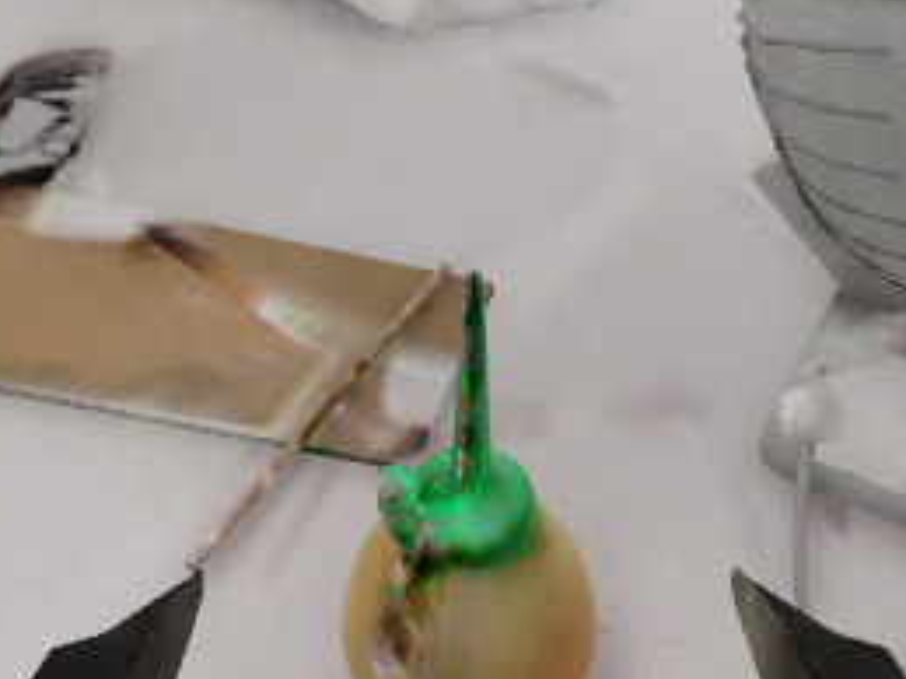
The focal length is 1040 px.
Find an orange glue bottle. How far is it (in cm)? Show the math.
Location: (418, 652)
Edge pixels: (343, 657), (597, 617)
Span in pixels = √((597 - 343)² + (657 - 617)²) = 257 px
Real span ≈ 5.8 cm
Distance = focal length × real span / span in pixels = 1040 × 5.8 / 257 = 23.5 cm
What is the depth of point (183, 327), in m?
0.359
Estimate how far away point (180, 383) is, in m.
0.340
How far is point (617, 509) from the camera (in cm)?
30.9
